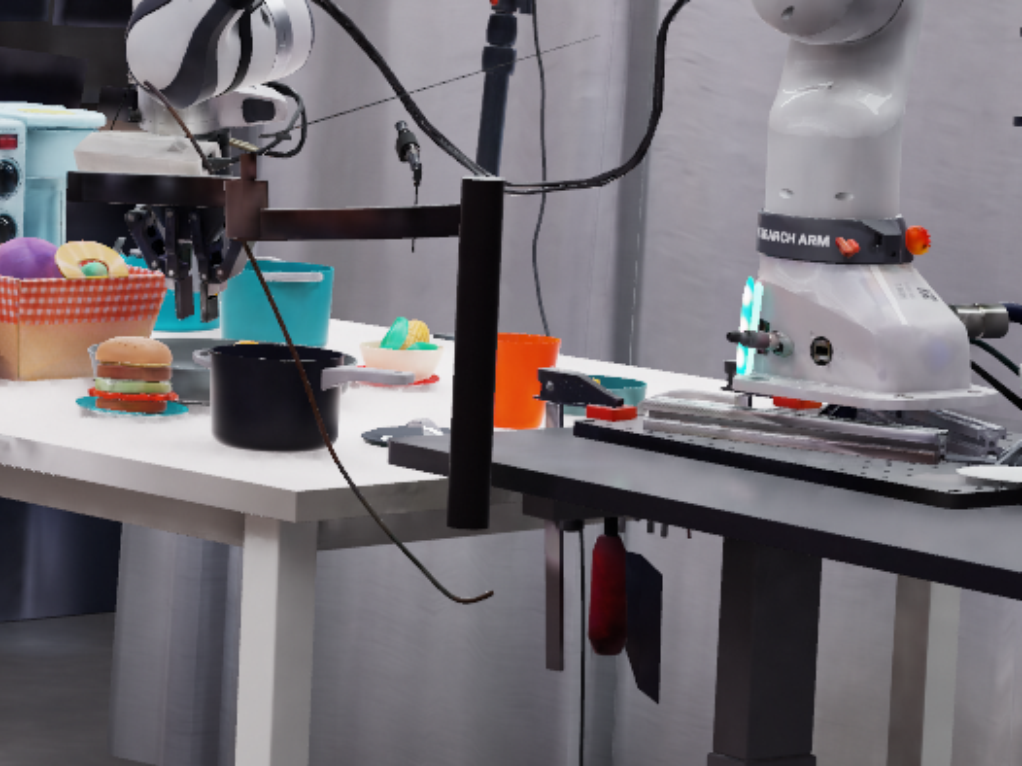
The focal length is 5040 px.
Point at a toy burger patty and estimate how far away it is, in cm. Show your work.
Pixel: (166, 374)
Endpoints: (97, 370), (170, 375)
Apparent size = √((170 − 97)² + (375 − 370)²) = 73 px
Physical size ≈ 6.5 cm
Distance = focal length × physical size ÷ apparent size = 5040 × 6.5 ÷ 73 = 448.8 cm
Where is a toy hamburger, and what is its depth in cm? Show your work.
Pixel: (136, 345)
Endpoints: (97, 349), (170, 349)
Apparent size = 170 − 97 = 73 px
Physical size ≈ 6.5 cm
Distance = focal length × physical size ÷ apparent size = 5040 × 6.5 ÷ 73 = 448.8 cm
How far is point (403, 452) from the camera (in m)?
4.05
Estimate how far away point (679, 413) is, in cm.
405.9
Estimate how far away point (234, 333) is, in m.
5.01
